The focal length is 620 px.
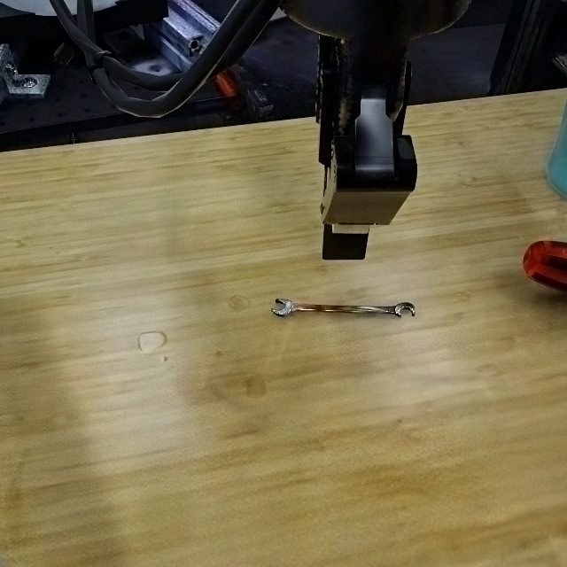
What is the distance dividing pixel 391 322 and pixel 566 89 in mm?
318

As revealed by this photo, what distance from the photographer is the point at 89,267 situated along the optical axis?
40.5 centimetres

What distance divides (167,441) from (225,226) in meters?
0.163

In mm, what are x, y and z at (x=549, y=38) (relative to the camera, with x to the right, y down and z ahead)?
(593, -546, 1379)

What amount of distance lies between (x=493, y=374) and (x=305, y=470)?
124 mm

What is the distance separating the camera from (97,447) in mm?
323

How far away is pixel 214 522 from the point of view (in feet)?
0.981

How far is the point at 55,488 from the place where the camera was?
1.013 feet

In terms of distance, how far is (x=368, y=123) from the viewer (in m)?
0.218

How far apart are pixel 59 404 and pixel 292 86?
1.407ft

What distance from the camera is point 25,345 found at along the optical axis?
36.5cm

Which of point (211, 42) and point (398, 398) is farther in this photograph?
point (398, 398)

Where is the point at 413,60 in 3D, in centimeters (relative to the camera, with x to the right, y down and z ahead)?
(43.7, -75.0, 208.5)

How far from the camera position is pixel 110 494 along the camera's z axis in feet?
1.008

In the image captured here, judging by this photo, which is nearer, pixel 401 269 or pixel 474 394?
pixel 474 394

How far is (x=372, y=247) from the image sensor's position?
42.0cm

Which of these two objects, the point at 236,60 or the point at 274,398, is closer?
the point at 236,60
